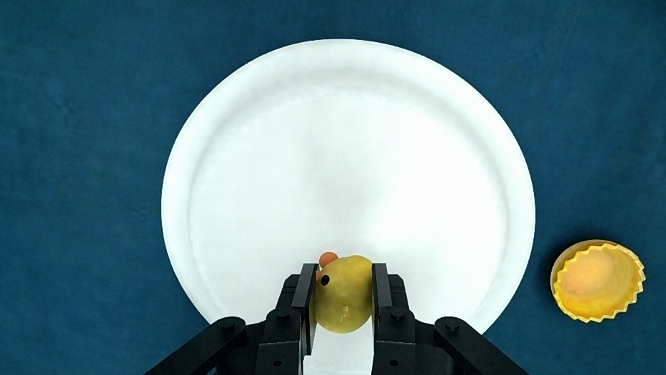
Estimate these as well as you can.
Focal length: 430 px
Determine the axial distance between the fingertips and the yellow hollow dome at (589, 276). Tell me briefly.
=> Estimated 49 millimeters.
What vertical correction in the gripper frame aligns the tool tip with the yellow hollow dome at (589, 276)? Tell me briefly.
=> Move the gripper 22 millimeters down.
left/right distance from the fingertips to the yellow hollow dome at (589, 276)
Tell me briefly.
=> Should be 137 millimeters right.
